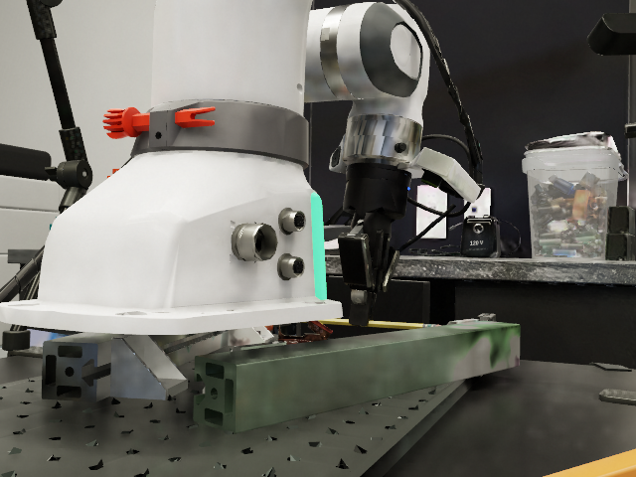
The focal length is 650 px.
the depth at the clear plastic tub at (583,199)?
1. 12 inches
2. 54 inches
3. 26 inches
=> 2. 54 inches
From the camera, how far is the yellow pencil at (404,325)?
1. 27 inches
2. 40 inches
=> 1. 27 inches
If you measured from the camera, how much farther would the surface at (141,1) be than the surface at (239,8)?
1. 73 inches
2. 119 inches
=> 1. 73 inches
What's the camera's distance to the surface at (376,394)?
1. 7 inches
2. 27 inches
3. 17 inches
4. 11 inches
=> 3. 17 inches
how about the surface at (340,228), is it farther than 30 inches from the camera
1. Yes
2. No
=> 1. Yes
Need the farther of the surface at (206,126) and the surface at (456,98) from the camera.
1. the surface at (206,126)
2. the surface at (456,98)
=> 2. the surface at (456,98)
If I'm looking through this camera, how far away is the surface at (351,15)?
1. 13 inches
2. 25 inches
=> 2. 25 inches
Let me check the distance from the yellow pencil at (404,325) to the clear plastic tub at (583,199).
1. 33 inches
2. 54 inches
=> 1. 33 inches
